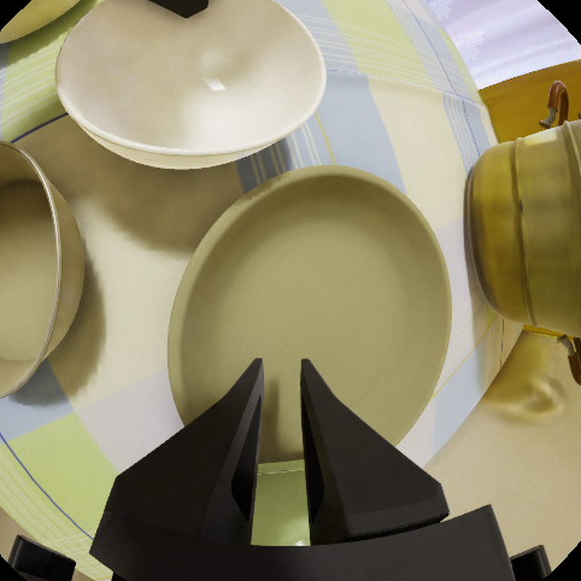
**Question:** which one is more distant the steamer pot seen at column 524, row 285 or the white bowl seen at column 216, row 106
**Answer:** That would be the steamer pot.

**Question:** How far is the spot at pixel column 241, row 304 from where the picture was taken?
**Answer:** Maybe 15.1 cm.

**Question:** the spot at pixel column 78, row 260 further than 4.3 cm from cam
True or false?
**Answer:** True.

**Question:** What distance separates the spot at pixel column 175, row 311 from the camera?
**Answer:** Its depth is about 10.3 cm.

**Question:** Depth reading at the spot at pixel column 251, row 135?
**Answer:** I'd say 12.1 cm.

